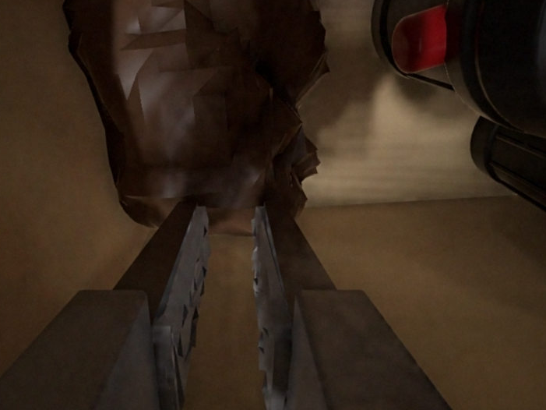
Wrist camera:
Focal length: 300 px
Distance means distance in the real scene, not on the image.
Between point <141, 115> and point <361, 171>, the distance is 7.4 cm.
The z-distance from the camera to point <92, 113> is 6.5 cm.
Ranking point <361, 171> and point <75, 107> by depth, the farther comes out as point <361, 171>.
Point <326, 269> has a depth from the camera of 8.4 cm.
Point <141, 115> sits 6.0 cm from the camera.
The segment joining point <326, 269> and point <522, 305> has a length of 4.2 cm.
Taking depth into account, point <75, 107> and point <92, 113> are 0.7 cm apart.
